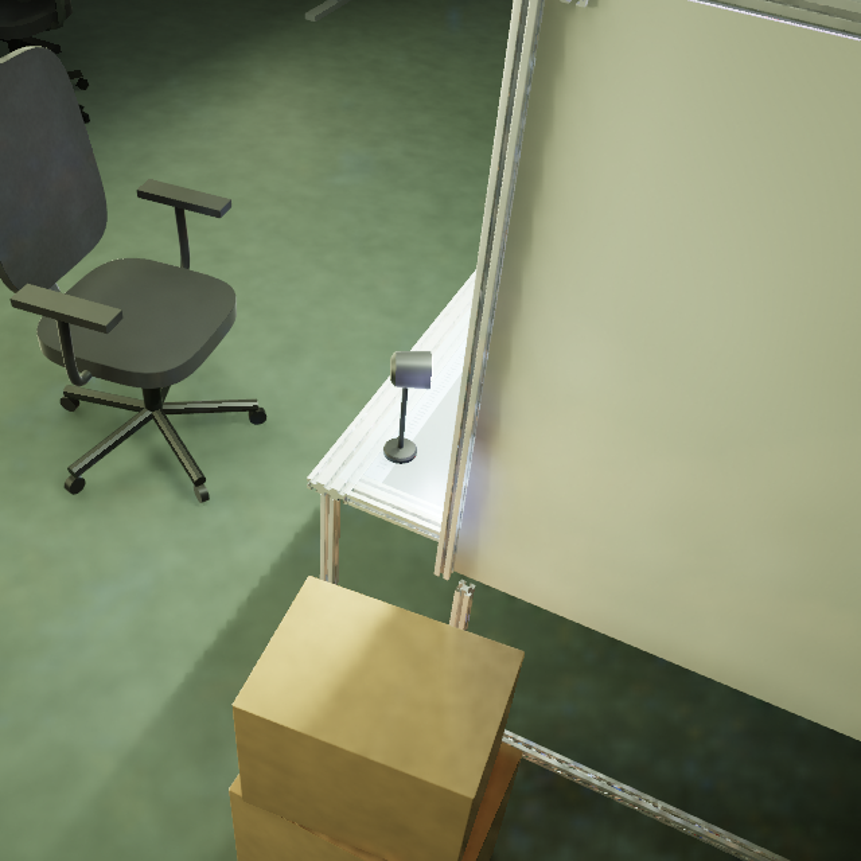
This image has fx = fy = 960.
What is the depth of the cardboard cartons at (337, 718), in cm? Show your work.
True size ≈ 43.1 cm
Edge pixels: (233, 717), (507, 721)
Size in pixels = sqrt((507 - 233)^2 + (721 - 717)^2) = 274 px
Depth = focal length * true size / size in pixels = 960 * 43.1 / 274 = 151.0 cm
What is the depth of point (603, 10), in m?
1.084
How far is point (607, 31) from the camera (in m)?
1.096
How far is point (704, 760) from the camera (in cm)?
234.4
